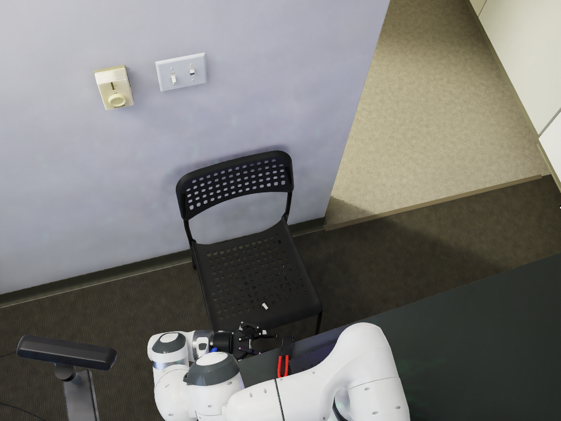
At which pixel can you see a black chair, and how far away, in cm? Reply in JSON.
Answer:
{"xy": [270, 315], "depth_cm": 208.6}

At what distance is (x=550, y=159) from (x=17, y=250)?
2.171 metres

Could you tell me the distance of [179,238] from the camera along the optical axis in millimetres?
2422

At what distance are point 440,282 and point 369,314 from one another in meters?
0.331

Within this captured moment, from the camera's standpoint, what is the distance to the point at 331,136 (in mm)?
2029

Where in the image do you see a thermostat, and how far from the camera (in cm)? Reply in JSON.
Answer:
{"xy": [116, 89], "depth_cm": 145.9}

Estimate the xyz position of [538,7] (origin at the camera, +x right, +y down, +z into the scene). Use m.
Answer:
(1.053, -0.829, 2.626)

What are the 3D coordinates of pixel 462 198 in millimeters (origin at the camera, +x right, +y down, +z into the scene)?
(795, -54, 2806)

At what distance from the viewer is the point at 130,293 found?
8.327 feet

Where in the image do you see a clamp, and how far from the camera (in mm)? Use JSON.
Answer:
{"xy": [287, 348], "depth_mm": 1692}

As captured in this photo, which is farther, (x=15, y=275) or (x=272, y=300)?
(x=15, y=275)

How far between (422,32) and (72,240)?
1986 millimetres

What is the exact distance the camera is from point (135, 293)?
253.9 centimetres

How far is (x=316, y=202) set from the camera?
247.2cm

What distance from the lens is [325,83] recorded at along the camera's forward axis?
68.68 inches

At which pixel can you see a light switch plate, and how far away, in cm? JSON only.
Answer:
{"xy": [183, 72], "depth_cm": 151.8}

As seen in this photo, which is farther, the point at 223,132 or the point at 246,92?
the point at 223,132

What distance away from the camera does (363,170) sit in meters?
2.830

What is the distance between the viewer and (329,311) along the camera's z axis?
2557mm

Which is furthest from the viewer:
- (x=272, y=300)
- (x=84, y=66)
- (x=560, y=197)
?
(x=560, y=197)

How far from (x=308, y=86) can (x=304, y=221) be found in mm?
960
